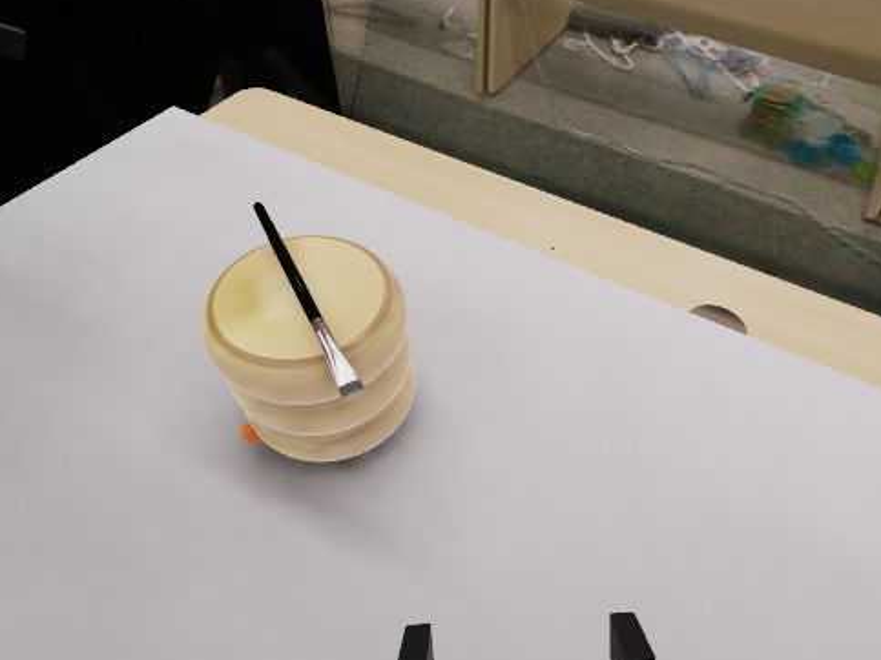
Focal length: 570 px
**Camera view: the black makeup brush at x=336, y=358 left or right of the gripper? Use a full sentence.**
The side of the gripper that the black makeup brush at x=336, y=358 is on is the left.

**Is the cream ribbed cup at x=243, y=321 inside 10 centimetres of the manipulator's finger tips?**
no

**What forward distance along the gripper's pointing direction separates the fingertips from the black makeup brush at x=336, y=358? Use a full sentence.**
The fingertips would draw level with the black makeup brush at x=336, y=358 after a forward move of 12.1 centimetres.

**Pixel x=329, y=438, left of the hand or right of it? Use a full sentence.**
For alignment with pixel x=329, y=438, the direction of travel is left.

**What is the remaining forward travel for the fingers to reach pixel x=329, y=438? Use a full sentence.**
Pixel x=329, y=438 lies ahead of the gripper tips, along the gripper axis, by 16.7 centimetres.

